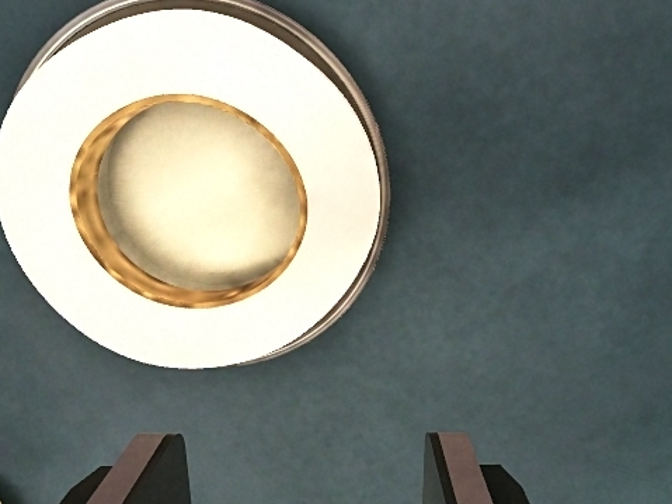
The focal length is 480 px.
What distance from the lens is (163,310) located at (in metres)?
0.175

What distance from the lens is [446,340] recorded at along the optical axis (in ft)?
0.663

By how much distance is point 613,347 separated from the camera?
0.654 feet

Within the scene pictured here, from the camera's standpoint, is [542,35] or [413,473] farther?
[413,473]

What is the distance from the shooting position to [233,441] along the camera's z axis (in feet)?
0.729

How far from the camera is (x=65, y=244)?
0.169 meters

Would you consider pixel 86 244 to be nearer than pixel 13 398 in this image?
Yes

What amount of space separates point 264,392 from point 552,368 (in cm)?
12.5

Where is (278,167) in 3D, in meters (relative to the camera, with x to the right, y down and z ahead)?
(-0.021, -0.032, 0.182)

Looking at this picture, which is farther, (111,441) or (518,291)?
(111,441)

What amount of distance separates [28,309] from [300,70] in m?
0.152

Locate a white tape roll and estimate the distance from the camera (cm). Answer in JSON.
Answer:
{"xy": [135, 73], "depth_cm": 15.3}

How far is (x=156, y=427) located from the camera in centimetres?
22.2

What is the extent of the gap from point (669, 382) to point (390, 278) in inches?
5.17

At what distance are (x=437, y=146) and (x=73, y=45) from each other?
0.410 feet

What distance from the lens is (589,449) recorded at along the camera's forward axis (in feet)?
0.706

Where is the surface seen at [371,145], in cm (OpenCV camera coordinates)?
(1.2, -3.7, 16.4)

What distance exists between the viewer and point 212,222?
0.622ft
